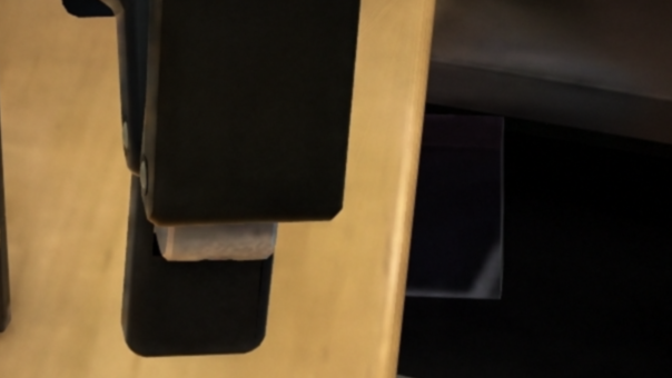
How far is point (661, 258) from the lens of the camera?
172.7 centimetres

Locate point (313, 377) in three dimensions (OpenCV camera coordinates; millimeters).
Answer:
(-6, 50, 777)

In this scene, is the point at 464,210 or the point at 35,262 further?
the point at 464,210

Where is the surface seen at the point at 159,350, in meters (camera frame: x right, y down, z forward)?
(-0.027, 0.025, 0.454)

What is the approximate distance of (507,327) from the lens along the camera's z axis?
65.28 inches

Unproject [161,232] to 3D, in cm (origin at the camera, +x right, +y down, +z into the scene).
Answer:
(-2.5, 0.6, 43.0)

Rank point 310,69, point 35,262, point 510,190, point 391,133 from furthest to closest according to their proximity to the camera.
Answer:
point 510,190
point 391,133
point 35,262
point 310,69

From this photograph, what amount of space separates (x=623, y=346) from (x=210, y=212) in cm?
127.0

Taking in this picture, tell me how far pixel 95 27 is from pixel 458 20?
435mm

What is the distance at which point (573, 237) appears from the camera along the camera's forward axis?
173.1 cm

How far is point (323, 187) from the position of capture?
0.405 metres

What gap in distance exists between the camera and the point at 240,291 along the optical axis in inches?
17.70

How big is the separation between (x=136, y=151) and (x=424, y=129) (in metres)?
0.842

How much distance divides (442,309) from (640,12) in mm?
376

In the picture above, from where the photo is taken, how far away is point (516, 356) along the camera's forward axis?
64.55 inches

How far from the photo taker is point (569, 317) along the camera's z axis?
1673mm

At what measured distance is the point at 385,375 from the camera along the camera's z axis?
0.782m

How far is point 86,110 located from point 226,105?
461mm

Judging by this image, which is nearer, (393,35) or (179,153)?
(179,153)

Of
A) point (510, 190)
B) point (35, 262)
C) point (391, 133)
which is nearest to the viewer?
point (35, 262)

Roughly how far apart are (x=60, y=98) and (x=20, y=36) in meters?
0.031

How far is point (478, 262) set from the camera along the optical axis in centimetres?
128.8

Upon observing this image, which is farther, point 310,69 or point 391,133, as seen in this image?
point 391,133
